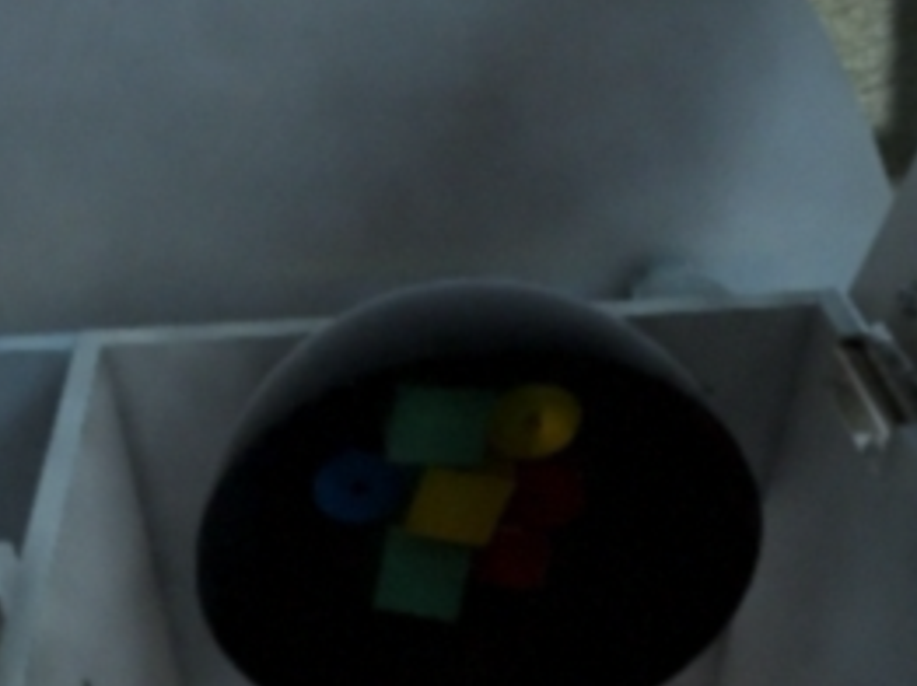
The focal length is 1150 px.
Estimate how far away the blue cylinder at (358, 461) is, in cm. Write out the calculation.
Actual size ≈ 3.6 cm
Endpoints: (358, 420), (358, 521)
Apparent size = 521 − 420 = 101 px
Distance = focal length × actual size / apparent size = 1150 × 3.6 / 101 = 41.0 cm
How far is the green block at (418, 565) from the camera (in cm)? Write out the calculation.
Actual size ≈ 3.8 cm
Endpoints: (364, 552), (464, 577)
Apparent size = √((464 − 364)² + (577 − 552)²) = 103 px
Distance = focal length × actual size / apparent size = 1150 × 3.8 / 103 = 42.4 cm
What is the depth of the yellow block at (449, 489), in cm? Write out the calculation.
Actual size ≈ 3.5 cm
Endpoints: (406, 485), (510, 496)
Apparent size = √((510 − 406)² + (496 − 485)²) = 105 px
Distance = focal length × actual size / apparent size = 1150 × 3.5 / 105 = 38.3 cm
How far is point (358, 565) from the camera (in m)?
0.436
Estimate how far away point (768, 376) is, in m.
0.398
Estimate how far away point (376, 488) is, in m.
0.398
